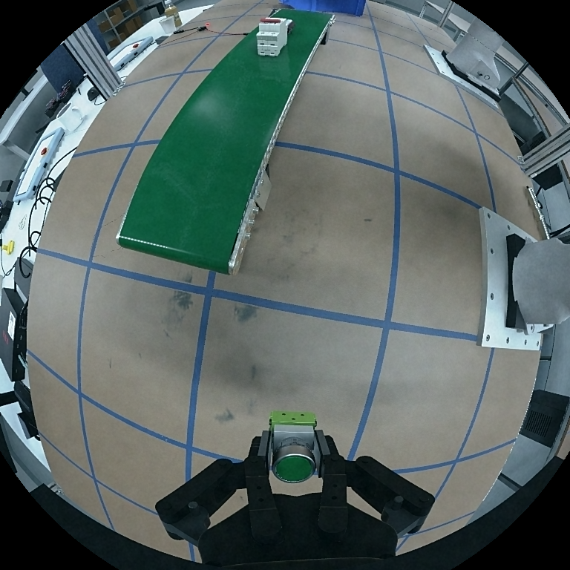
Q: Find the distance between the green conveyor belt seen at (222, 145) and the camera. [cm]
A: 23.2 cm
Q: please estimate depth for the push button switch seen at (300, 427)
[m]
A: 0.149 m
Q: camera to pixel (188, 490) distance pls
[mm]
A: 74 mm
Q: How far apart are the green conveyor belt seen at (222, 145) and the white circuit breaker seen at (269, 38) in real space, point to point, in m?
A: 0.248 m
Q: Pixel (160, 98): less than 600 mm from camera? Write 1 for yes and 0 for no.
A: 1
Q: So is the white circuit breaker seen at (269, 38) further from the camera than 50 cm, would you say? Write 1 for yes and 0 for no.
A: 0
